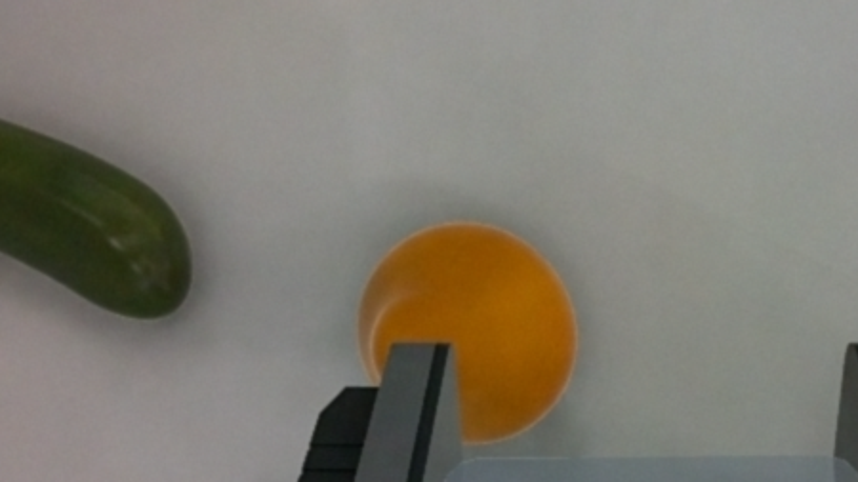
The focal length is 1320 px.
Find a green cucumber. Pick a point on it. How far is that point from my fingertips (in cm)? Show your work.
Where the fingertips would meet: pixel (650, 429), depth ≈ 15.2 cm
Green cucumber: pixel (40, 200), depth ≈ 41.0 cm
Ahead = object depth − fingertip depth = 41.0 − 15.2 = 25.8 cm
Right of the fingertips ≈ -18.2 cm
Down from the fingertips ≈ -4.4 cm
Total distance = √(ahead² + right² + down²) = √(25.8² + (-18.2)² + (-4.4)²) = 31.9 cm
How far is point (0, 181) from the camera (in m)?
0.41
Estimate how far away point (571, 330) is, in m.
0.41
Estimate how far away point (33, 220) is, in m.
0.41
